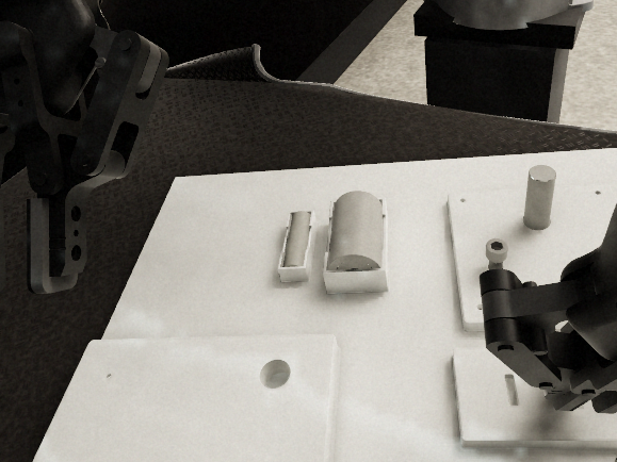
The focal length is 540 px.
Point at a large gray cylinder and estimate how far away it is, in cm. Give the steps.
Pixel: (348, 233)
Edges: (331, 230), (382, 230)
Size in the image = 382 - 331 = 51 px
Real size ≈ 3.3 cm
Distance from the camera = focal length × real size / size in the image = 540 × 3.3 / 51 = 34.9 cm
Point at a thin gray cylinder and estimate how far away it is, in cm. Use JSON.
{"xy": [296, 248], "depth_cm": 36.1}
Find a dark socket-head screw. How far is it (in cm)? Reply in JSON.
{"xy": [493, 250], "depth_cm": 32.0}
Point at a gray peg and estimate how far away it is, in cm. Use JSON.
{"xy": [545, 188], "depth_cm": 33.1}
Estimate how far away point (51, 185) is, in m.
0.212
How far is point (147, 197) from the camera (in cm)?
45.8
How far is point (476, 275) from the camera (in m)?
0.332
